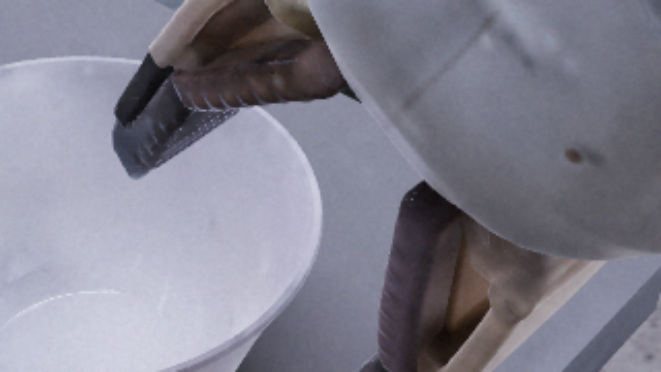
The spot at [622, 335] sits forty-eight centimetres from the camera.
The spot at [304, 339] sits forty-four centimetres from the camera.
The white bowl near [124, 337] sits forty-three centimetres from the camera.
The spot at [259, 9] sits thirty centimetres from the camera.
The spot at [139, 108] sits thirty-one centimetres from the camera.
